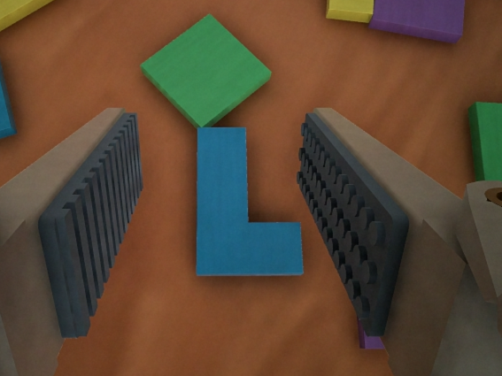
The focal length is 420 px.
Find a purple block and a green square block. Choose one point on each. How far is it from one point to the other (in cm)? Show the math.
Purple block: pixel (417, 16), depth: about 14.0 cm
Green square block: pixel (208, 68), depth: about 13.4 cm
Offset across the image: about 7.2 cm
Depth offset = 14.0 - 13.4 = 0.6 cm
Distance = sqrt(offset across the image^2 + depth offset^2) = sqrt(7.2^2 + 0.6^2) = 7.2 cm
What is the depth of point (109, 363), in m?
0.115
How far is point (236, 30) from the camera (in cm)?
14.4
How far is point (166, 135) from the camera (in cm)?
13.3
